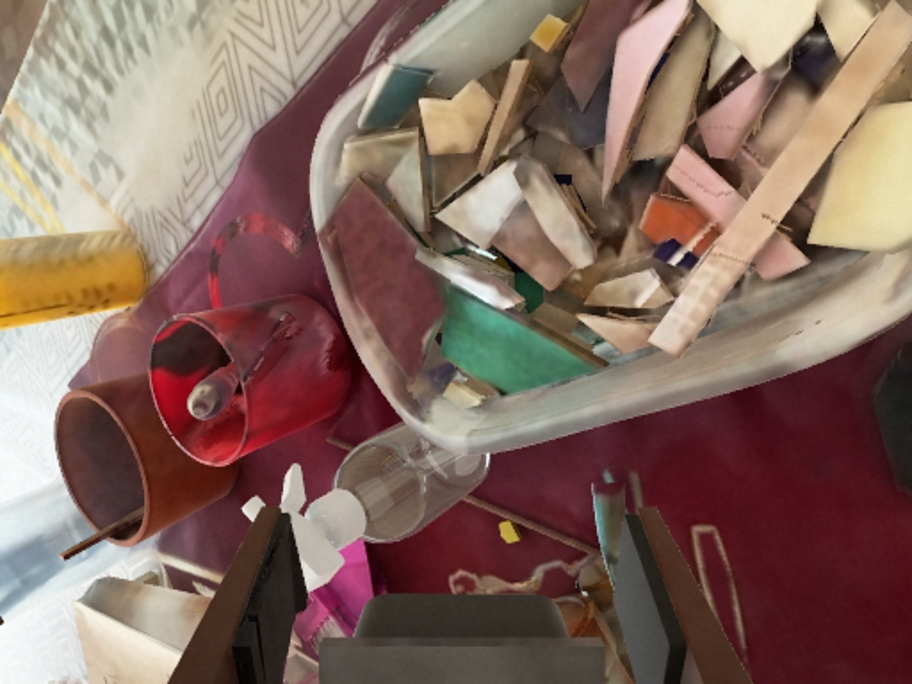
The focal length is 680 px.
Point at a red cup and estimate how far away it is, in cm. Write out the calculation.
Location: (278, 396)
Edges: (157, 411), (338, 324)
Size in the image = √((338 - 157)² + (411 - 324)²) = 201 px
Physical size ≈ 12.9 cm
Distance from the camera = focal length · physical size / size in the image = 680 · 12.9 / 201 = 43.6 cm
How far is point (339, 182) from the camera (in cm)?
37.0
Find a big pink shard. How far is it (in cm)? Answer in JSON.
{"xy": [654, 32], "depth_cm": 27.2}
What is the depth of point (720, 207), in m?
0.27
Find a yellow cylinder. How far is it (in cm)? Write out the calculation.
Location: (31, 271)
Edges: (66, 233), (74, 316)
Size in the image = √((74 - 66)² + (316 - 233)²) = 83 px
Physical size ≈ 6.5 cm
Distance from the camera = focal length · physical size / size in the image = 680 · 6.5 / 83 = 53.3 cm
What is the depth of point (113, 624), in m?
0.59
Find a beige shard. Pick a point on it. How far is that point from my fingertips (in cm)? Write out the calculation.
Where the fingertips would meet: at (458, 556), depth ≈ 15.4 cm
Beige shard: at (547, 207), depth ≈ 31.3 cm
Forward = object depth - fingertip depth = 31.3 - 15.4 = 15.9 cm
Right of the fingertips ≈ 4.1 cm
Down from the fingertips ≈ -11.0 cm
Distance = √(forward² + right² + down²) = √(15.9² + 4.1² + (-11.0)²) = 19.8 cm
